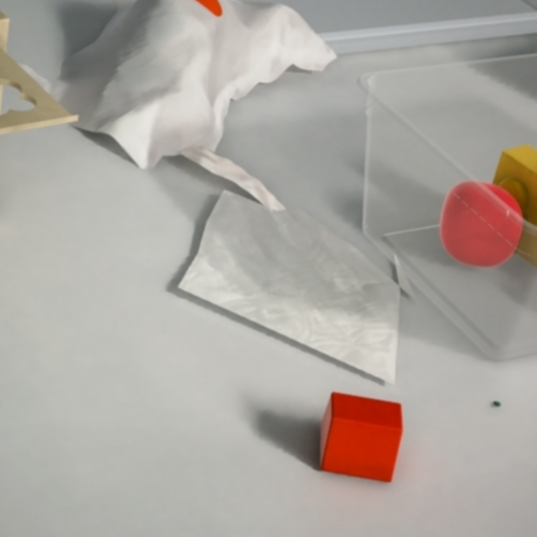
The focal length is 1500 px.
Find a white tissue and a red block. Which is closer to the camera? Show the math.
White tissue: at (325, 279), depth ≈ 98.2 cm
Red block: at (355, 421), depth ≈ 81.7 cm
Depths: 81.7 < 98.2
Closer to the camera: red block
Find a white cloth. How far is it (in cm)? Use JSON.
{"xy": [162, 62], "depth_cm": 111.3}
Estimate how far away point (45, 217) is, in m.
1.000
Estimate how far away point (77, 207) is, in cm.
101.6
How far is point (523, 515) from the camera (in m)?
0.822
